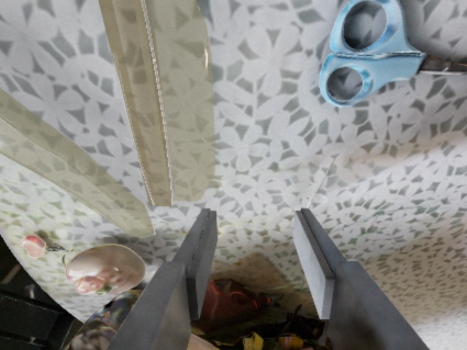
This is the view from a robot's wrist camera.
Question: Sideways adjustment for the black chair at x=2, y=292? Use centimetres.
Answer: Left by 27.7 centimeters.

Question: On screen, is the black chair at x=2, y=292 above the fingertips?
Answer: No.

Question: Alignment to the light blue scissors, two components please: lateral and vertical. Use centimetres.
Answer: Right by 7.2 centimeters / up by 8.0 centimeters.

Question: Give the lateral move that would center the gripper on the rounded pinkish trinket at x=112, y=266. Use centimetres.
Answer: Left by 11.0 centimeters.

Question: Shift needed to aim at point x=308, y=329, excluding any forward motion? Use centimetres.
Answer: Right by 7.2 centimeters / down by 21.0 centimeters.

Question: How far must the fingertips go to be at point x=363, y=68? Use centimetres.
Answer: 9.6 centimeters.

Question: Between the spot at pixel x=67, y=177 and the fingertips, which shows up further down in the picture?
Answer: The fingertips.

